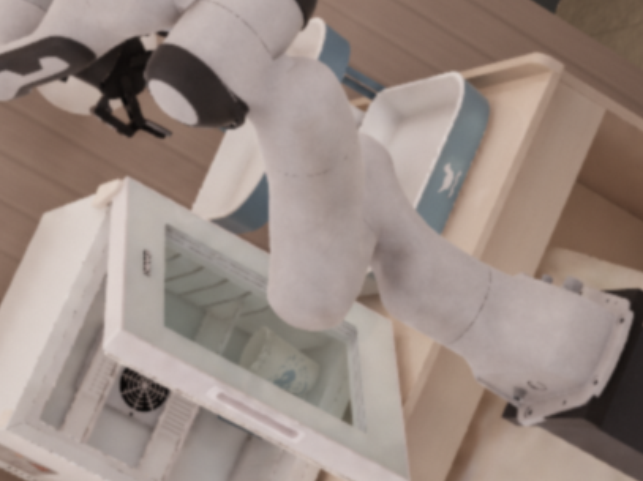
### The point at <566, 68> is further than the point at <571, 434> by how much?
4.2 ft

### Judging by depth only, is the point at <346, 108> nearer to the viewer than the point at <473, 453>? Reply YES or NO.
YES

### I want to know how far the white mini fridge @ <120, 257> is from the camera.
10.6 ft

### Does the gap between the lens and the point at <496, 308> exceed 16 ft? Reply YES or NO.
NO

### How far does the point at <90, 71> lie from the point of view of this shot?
10.1 ft

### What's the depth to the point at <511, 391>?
9.8 ft

